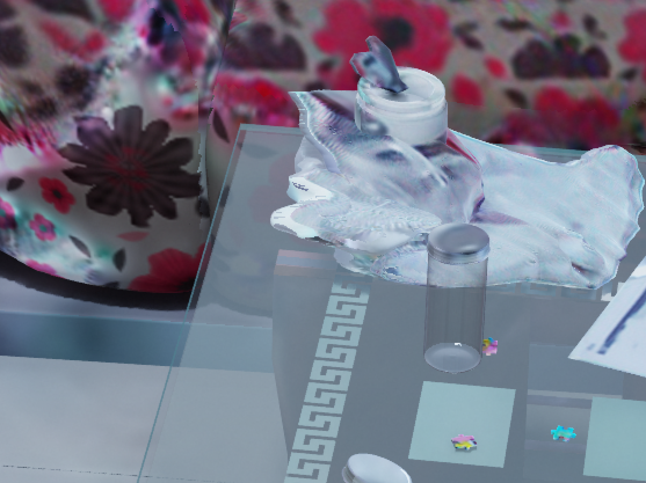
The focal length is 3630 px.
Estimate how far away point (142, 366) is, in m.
3.911
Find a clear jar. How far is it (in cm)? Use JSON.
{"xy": [456, 344], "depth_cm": 309.8}
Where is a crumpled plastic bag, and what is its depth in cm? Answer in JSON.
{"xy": [433, 175], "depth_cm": 320.7}
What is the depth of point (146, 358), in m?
3.910
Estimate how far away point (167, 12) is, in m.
3.675
